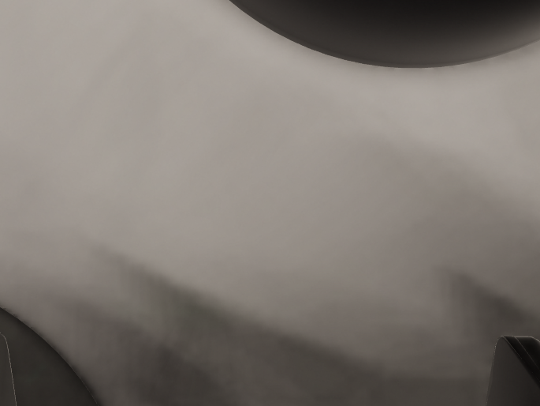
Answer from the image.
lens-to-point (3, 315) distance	17.5 cm.
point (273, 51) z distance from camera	16.8 cm.
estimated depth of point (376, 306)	18.1 cm.
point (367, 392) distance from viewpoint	18.5 cm.
